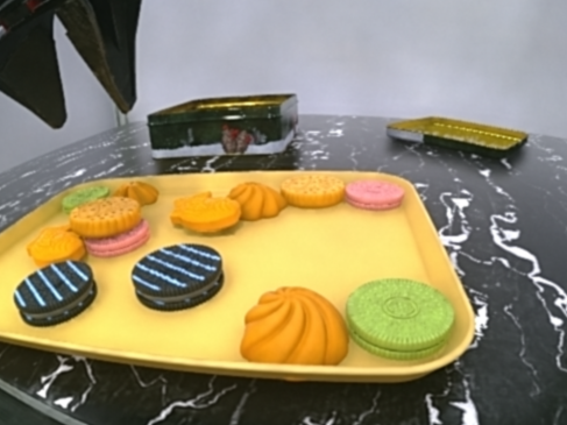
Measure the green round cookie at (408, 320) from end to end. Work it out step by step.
True size: about 4.3 cm
Edge pixels: (345, 308), (451, 329)
Apparent size = sqrt((451 - 345)^2 + (329 - 308)^2) = 108 px
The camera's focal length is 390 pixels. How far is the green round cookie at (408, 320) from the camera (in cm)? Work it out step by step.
Depth = focal length * true size / apparent size = 390 * 4.3 / 108 = 15.5 cm
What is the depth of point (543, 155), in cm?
46.1
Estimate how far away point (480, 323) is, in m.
0.163
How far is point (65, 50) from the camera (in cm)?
66.3
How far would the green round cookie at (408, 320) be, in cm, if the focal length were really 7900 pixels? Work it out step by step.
Depth = focal length * true size / apparent size = 7900 * 4.3 / 108 = 314.5 cm
